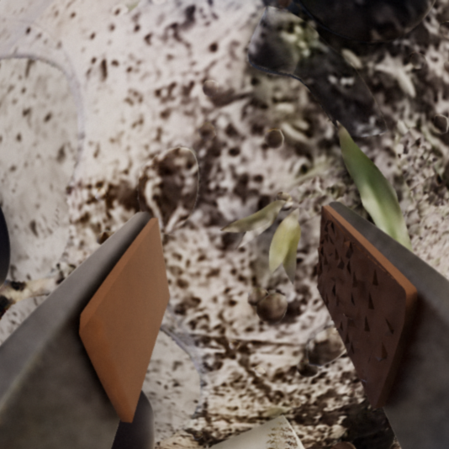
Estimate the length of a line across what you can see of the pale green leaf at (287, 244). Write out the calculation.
Physical span ≈ 1.1 cm
Endpoints: (271, 242), (297, 246)
Span in the image = √((297 − 271)² + (246 − 242)²) = 26 px
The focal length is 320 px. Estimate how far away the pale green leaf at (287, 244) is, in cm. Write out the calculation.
Distance = focal length × physical span ÷ span in the image = 320 × 1.1 ÷ 26 = 13.5 cm
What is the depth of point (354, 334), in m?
0.060
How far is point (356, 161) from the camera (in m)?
0.121
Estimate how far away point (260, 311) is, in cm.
14.0
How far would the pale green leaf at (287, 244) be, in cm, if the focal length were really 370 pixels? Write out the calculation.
Distance = focal length × physical span ÷ span in the image = 370 × 1.1 ÷ 26 = 15.7 cm
